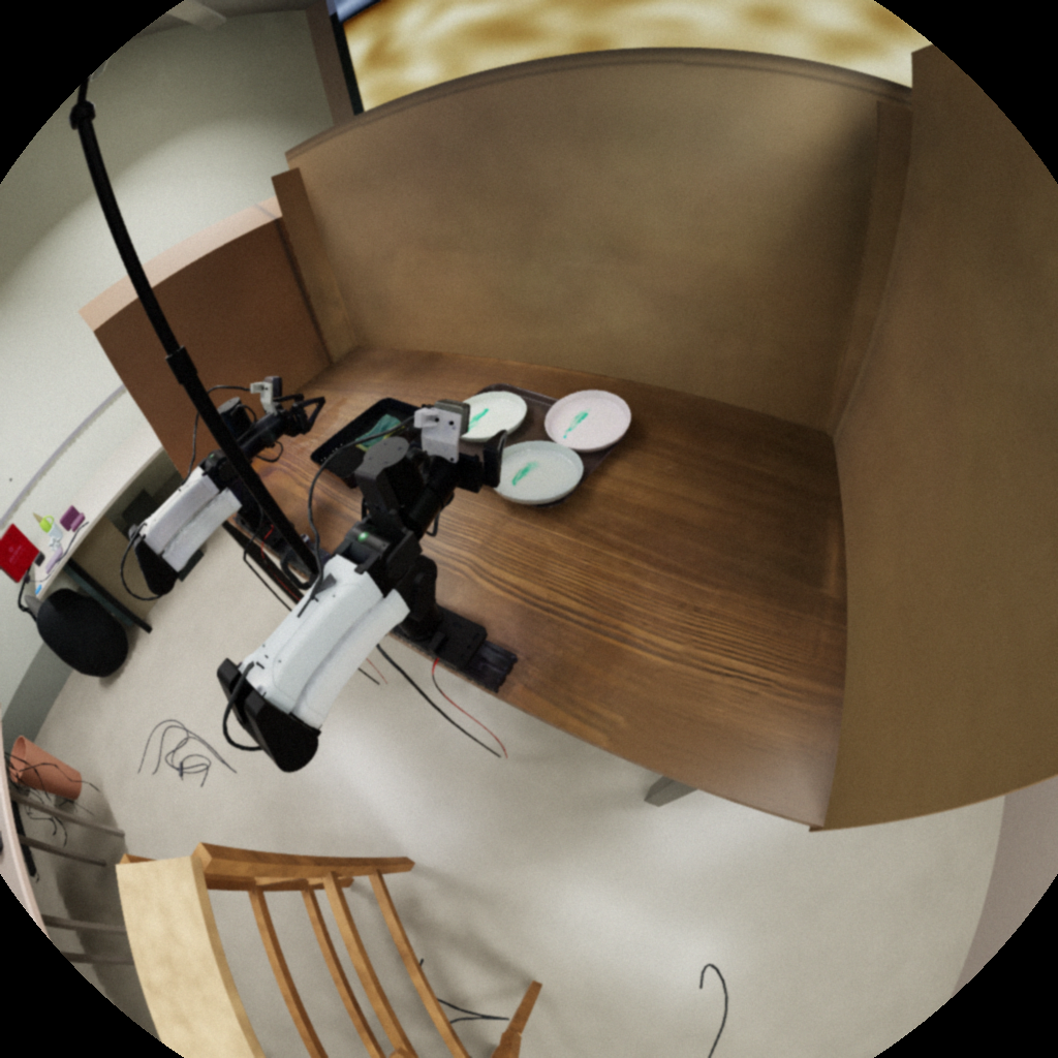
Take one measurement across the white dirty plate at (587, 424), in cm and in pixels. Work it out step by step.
Real size ~ 18.3 cm
Edge pixels: (544, 421), (629, 421)
Apparent size = 629 - 544 = 85 px
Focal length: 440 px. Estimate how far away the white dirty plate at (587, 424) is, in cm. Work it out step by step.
Depth = focal length * real size / apparent size = 440 * 18.3 / 85 = 94.7 cm
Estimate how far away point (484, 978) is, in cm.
72.9
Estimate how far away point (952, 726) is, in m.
0.23
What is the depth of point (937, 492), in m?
0.35
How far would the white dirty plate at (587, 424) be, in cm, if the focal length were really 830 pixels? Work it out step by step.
Depth = focal length * real size / apparent size = 830 * 18.3 / 85 = 178.7 cm
